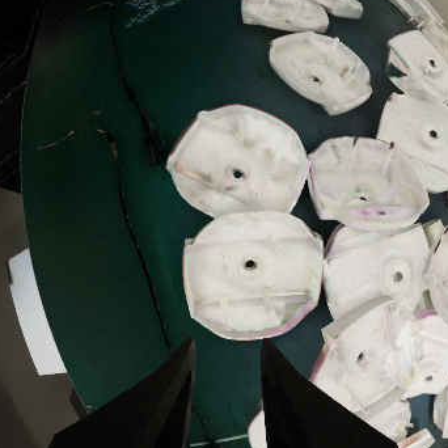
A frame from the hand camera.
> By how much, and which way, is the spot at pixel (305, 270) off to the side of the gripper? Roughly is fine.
right 6 centimeters
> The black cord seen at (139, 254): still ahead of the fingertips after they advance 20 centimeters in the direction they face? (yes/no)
no
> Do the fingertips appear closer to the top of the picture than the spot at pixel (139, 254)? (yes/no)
no
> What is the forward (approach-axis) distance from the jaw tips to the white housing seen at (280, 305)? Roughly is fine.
8 centimeters
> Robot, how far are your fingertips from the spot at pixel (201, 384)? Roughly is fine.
14 centimeters
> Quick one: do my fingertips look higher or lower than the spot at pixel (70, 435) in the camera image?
higher
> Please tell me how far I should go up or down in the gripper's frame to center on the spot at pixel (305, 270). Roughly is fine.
down 1 centimeter
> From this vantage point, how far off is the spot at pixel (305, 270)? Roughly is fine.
20 centimeters
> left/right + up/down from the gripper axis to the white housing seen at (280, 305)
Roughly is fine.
right 4 centimeters and down 4 centimeters
